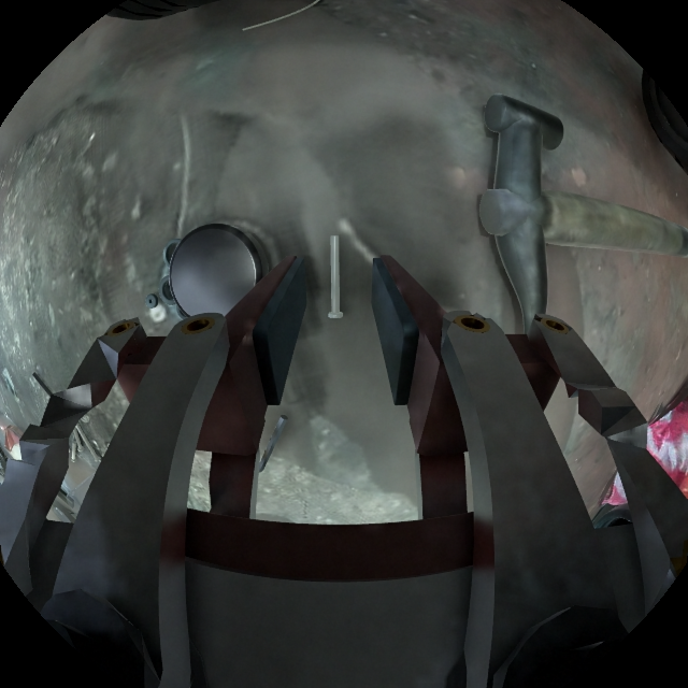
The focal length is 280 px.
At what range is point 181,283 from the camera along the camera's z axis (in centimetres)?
11.1

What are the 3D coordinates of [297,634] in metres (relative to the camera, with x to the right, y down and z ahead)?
(-0.003, 0.020, 0.012)

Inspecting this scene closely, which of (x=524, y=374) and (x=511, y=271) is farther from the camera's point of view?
(x=511, y=271)

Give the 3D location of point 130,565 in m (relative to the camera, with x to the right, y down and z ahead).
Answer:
(-0.015, 0.015, 0.011)

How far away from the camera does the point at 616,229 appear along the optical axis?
3.58 inches

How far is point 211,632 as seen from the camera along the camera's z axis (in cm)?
1.1

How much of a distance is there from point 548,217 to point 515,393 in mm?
117

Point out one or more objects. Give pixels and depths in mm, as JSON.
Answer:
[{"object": "wooden handled hammer", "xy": [507, 212], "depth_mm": 95}, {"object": "single silver bolt", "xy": [335, 255], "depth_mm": 120}]

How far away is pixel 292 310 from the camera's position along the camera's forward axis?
0.080 meters

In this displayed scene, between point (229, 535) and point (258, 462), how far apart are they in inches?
1.44

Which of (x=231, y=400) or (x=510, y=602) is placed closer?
(x=510, y=602)

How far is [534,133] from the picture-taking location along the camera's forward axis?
0.272ft

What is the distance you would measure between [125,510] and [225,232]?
0.372 ft

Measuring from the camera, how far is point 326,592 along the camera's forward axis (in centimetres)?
1.5

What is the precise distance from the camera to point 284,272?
83mm

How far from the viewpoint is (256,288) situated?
7.0cm

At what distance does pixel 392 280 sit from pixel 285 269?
0.034 metres
